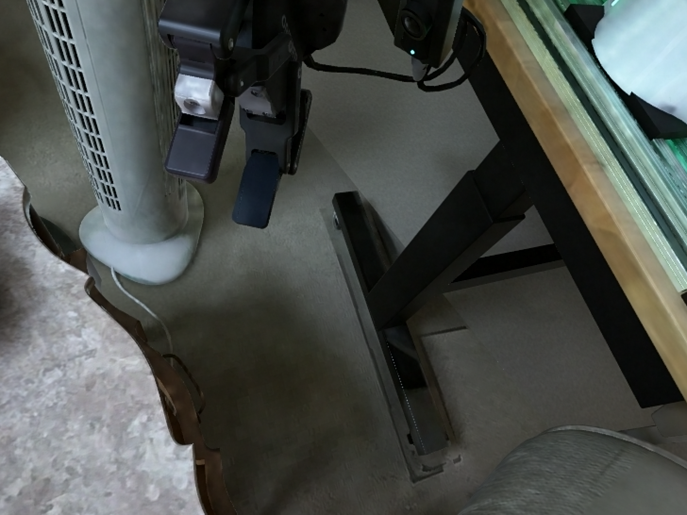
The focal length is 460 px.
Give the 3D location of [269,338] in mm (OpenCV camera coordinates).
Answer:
(-163, 178, 1003)

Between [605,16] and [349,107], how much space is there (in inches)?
38.60

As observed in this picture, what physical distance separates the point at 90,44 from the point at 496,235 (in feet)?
1.861

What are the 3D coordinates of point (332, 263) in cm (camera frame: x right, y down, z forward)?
(-2.6, 1.5, 112.7)

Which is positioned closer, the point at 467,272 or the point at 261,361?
the point at 467,272

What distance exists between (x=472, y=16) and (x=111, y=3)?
40.5 cm

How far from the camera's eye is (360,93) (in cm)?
142.1

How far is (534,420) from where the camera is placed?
1074mm

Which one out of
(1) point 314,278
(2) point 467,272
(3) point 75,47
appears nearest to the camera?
(3) point 75,47

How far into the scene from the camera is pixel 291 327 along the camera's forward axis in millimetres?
1026

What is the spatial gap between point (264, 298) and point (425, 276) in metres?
0.427

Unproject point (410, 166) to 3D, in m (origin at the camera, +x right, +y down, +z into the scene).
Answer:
(0.196, -0.267, 1.337)

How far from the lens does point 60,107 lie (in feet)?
3.711

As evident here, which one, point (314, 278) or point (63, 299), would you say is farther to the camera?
point (314, 278)

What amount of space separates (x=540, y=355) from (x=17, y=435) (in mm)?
1110

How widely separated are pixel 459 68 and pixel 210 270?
1.144 meters

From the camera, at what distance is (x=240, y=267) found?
3.480 ft

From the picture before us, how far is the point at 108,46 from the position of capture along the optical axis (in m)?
0.553

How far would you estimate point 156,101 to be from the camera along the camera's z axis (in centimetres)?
65.2

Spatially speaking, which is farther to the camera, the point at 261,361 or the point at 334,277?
the point at 334,277

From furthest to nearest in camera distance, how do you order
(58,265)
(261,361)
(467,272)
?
(261,361), (467,272), (58,265)

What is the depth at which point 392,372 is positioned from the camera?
963mm

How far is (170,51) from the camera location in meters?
0.613
